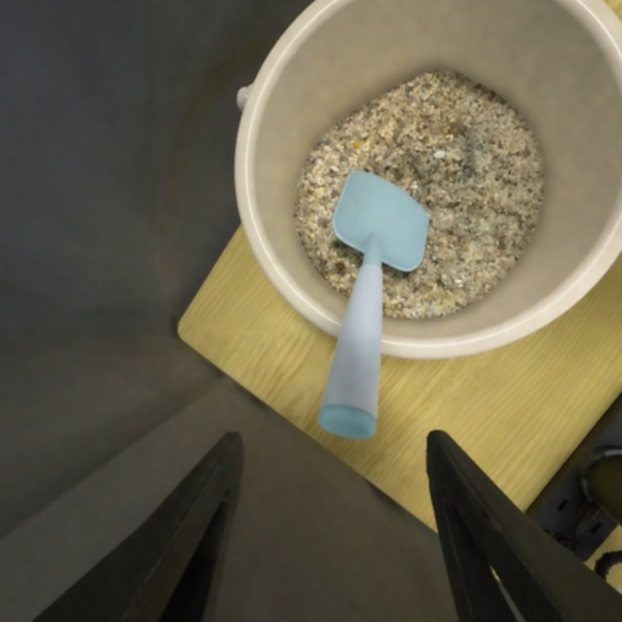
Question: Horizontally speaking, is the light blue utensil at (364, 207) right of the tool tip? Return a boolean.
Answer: true

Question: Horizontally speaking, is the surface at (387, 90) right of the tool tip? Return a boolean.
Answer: true

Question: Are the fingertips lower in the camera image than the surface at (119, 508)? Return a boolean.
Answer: false

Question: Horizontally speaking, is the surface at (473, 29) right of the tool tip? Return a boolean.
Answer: true

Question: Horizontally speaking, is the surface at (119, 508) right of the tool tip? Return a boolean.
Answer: false

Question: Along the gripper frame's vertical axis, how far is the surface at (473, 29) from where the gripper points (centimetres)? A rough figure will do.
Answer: up: 16cm

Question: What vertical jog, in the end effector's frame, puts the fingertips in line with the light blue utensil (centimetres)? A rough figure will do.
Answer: up: 5cm

